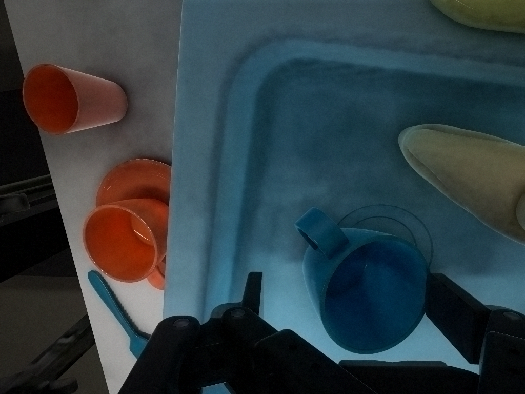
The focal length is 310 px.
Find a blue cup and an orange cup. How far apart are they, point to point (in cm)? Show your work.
Blue cup: pixel (368, 278), depth ≈ 18.6 cm
Orange cup: pixel (61, 110), depth ≈ 21.7 cm
Difference in the image plane ≈ 22.8 cm
Depth difference = 21.7 − 18.6 = 3.1 cm
Straight-line distance = √(difference in the image plane² + depth difference²) = √(22.8² + 3.1²) = 23.0 cm
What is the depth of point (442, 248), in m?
0.175
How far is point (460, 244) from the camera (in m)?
0.172
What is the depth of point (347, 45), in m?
0.110
